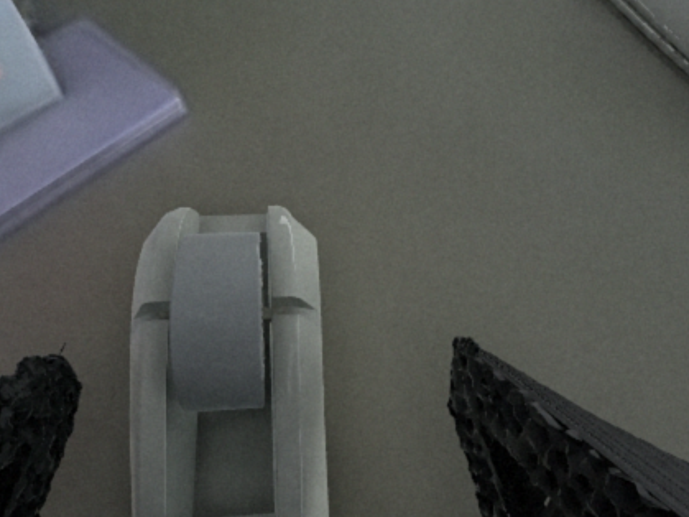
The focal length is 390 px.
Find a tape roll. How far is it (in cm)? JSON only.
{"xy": [227, 374], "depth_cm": 8.0}
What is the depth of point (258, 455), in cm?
11.4
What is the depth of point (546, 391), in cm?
7.0
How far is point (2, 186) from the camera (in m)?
0.158
